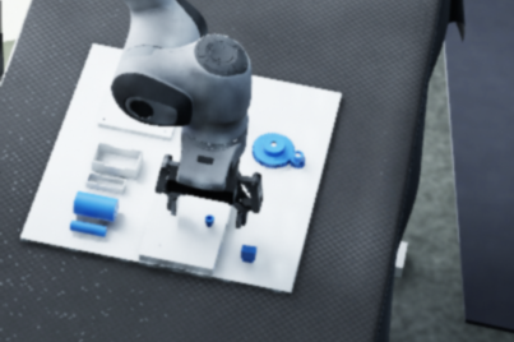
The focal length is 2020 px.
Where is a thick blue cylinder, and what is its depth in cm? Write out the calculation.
Position in the image: (83, 208)
Opposite edges: (74, 201), (118, 211)
Apparent span = √((118 - 74)² + (211 - 201)²) = 45 px
Real span ≈ 6.3 cm
Depth = focal length × real span / apparent span = 2020 × 6.3 / 45 = 282.8 cm
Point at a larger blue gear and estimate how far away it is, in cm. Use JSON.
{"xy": [286, 146], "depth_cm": 295.7}
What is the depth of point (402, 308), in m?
3.801
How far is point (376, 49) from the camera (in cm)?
312.6
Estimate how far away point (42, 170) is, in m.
2.896
